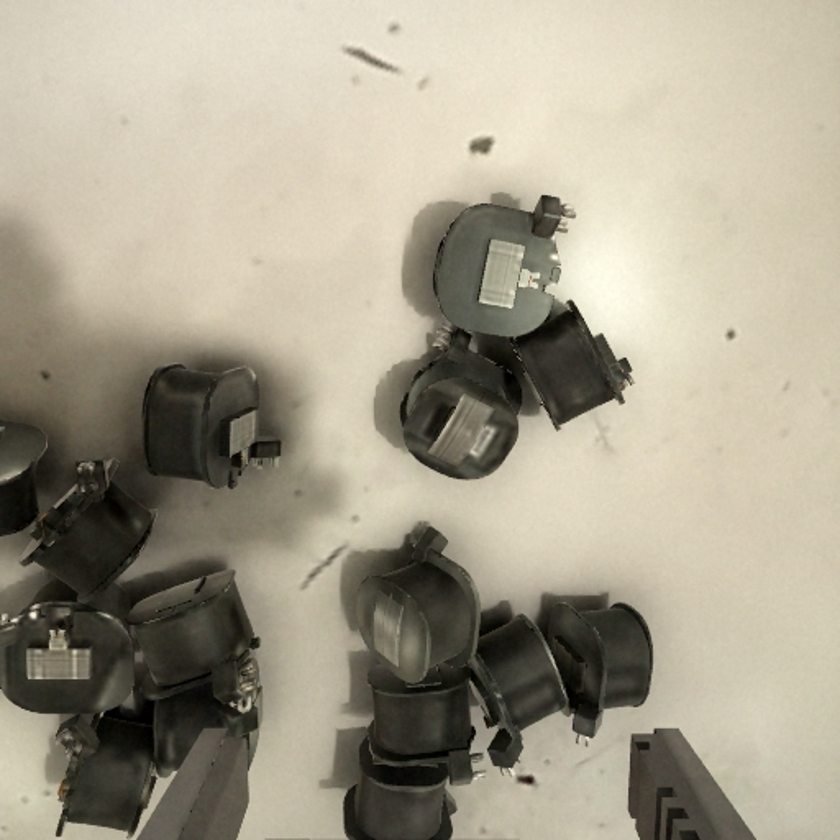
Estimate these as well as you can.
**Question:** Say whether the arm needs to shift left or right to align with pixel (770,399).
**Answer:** right

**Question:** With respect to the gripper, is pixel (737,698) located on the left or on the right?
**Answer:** right

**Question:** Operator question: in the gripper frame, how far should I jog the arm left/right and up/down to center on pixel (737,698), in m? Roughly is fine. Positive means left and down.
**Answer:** [-0.11, 0.07]

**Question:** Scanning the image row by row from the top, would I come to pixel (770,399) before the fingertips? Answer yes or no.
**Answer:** Yes.

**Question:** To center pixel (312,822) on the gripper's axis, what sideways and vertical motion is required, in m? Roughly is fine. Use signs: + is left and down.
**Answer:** [0.04, 0.10]

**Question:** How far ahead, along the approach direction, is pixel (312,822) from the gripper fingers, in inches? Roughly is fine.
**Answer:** 5

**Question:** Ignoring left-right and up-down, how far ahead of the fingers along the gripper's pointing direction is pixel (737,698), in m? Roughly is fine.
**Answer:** 0.14

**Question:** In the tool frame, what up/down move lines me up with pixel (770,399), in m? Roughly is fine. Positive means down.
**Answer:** -0.04

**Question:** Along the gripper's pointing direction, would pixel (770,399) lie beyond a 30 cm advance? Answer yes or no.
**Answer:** No.

